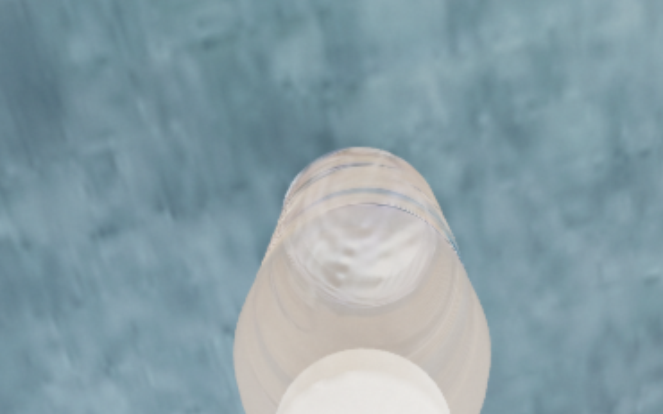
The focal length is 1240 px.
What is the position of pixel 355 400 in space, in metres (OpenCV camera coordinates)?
(0.004, 0.030, 0.194)

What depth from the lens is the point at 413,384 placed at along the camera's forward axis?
0.195 metres

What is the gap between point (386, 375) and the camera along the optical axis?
0.194 metres

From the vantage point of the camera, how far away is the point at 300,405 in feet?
0.639

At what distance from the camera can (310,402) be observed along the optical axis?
19.5cm

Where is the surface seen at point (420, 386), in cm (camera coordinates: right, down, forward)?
(1.4, 2.8, 19.6)

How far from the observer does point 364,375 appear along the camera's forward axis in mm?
194

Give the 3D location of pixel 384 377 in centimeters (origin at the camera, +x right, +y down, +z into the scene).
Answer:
(0.8, 2.7, 19.4)

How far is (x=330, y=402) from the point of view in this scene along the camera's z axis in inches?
7.66

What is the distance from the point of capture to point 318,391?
19.4 centimetres

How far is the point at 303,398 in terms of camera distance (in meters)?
0.195

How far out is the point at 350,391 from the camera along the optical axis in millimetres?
194
